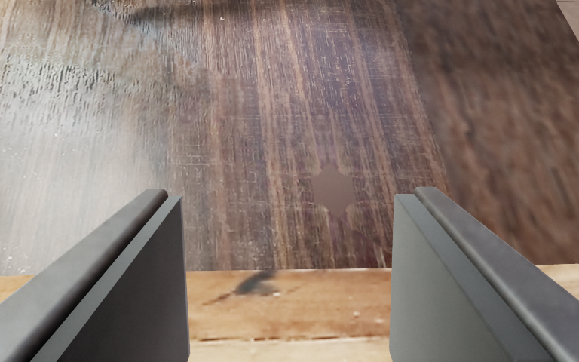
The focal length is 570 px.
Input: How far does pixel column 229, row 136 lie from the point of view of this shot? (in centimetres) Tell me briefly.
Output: Close to 29.2 cm.
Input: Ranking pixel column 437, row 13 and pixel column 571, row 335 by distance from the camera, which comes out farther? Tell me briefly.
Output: It would be pixel column 437, row 13.
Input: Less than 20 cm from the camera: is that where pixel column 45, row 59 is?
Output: nope
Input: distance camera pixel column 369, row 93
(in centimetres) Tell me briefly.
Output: Looks like 31.7 cm.
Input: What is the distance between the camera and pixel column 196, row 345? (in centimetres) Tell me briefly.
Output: I'd estimate 15.1 cm.
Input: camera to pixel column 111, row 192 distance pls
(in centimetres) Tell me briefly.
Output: Somewhere near 26.7 cm.
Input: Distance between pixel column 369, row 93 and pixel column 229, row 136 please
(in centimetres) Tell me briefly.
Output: Roughly 8.4 cm.
